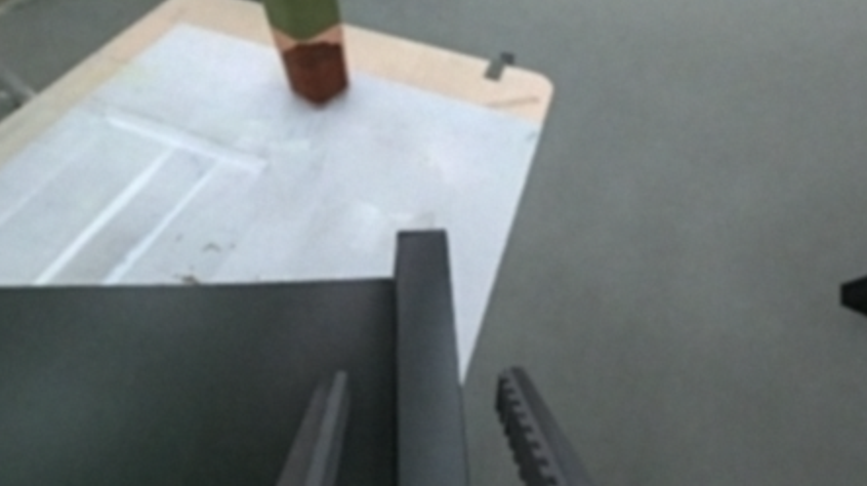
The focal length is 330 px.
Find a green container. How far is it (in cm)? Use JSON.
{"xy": [297, 8], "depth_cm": 29.1}
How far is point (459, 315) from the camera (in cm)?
27.2
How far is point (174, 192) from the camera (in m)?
0.33
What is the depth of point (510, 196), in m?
0.33
